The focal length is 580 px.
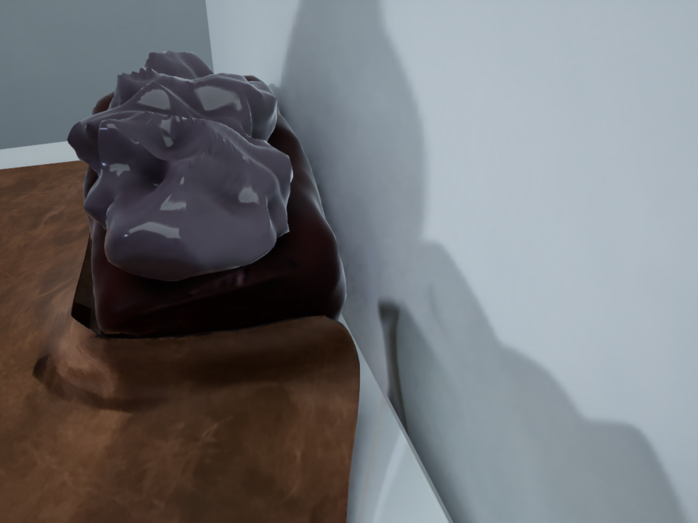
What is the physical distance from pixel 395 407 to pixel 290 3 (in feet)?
1.076

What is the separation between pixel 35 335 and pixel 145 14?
648 mm

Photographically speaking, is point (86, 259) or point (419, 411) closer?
point (419, 411)

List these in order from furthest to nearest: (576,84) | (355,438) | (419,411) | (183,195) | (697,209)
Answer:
(355,438) → (419,411) → (183,195) → (576,84) → (697,209)

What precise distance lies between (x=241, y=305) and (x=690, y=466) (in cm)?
24.0

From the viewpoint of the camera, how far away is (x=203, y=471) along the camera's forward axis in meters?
0.324

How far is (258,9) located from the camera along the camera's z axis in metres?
0.574

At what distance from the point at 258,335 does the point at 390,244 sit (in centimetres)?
10.0

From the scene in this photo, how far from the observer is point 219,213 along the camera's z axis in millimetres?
303

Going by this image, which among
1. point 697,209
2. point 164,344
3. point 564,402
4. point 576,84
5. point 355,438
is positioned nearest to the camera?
point 697,209

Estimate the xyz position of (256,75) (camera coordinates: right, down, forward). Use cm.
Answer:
(-10.3, -20.8, 64.7)

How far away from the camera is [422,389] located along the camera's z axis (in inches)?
14.25

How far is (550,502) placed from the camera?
0.813ft

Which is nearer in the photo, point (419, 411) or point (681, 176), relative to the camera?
point (681, 176)

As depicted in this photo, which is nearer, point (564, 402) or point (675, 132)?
point (675, 132)

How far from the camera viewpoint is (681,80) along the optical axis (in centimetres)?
14.9

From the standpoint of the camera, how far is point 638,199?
17.0 cm

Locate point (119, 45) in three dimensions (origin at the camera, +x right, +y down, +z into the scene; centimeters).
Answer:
(-35.4, -33.4, 89.2)

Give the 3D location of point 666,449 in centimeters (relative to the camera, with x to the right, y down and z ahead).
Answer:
(9.8, 5.8, 17.9)

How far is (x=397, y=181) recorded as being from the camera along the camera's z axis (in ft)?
1.098

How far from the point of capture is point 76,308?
488 mm

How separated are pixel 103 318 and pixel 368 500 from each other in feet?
0.647

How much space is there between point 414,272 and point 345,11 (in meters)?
0.168
